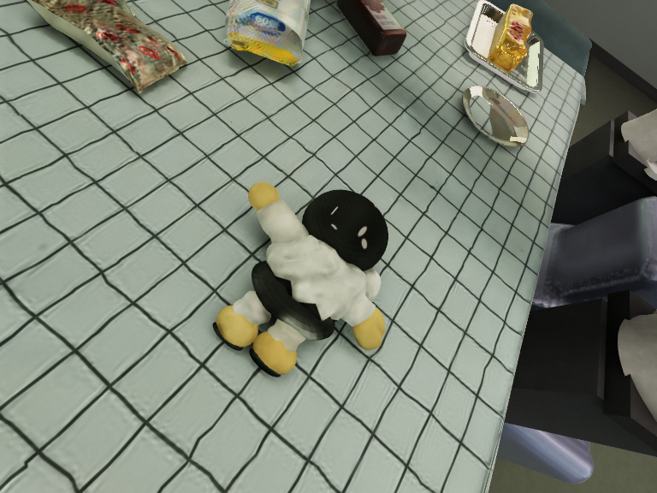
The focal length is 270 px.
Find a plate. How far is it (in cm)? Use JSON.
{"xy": [506, 114], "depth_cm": 48.6}
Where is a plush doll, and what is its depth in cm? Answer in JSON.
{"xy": [331, 276], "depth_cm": 20.1}
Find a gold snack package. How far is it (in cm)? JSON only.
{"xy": [515, 15], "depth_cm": 55.8}
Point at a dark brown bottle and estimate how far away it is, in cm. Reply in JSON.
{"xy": [370, 20], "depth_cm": 41.6}
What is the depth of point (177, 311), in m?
0.225
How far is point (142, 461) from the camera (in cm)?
18.5
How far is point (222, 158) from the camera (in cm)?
29.2
